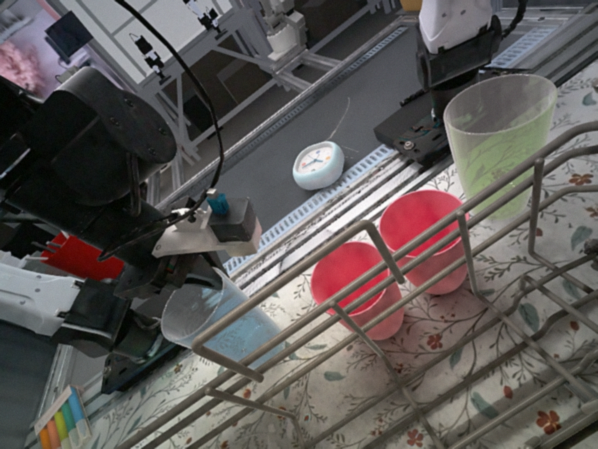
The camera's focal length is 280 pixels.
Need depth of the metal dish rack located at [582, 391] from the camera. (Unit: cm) ~19.8 cm
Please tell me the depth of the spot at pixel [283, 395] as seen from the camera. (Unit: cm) ~33.6 cm
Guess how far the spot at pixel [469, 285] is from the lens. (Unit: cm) ~30.9 cm
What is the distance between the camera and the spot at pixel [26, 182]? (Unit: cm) ~19.4 cm
